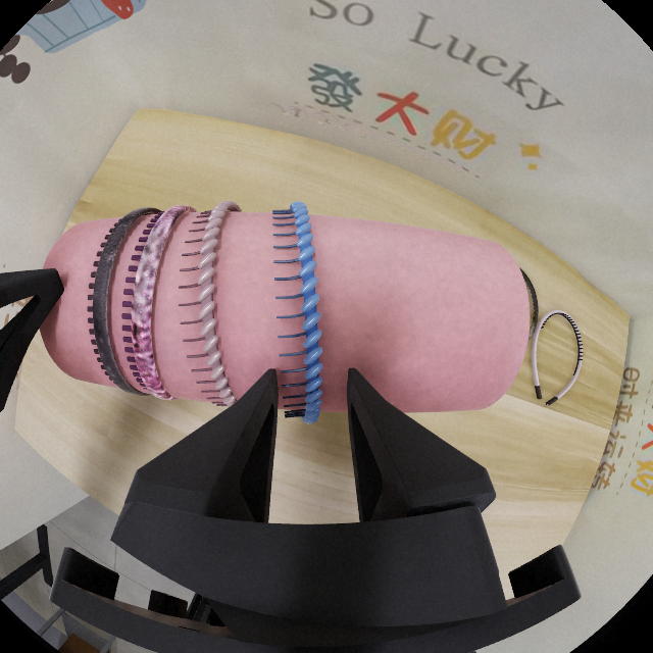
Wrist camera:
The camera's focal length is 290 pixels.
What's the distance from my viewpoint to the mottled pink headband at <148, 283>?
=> 10.9 cm
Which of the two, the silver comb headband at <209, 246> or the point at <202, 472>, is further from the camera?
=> The silver comb headband at <209, 246>
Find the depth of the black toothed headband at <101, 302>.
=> 10.7 cm
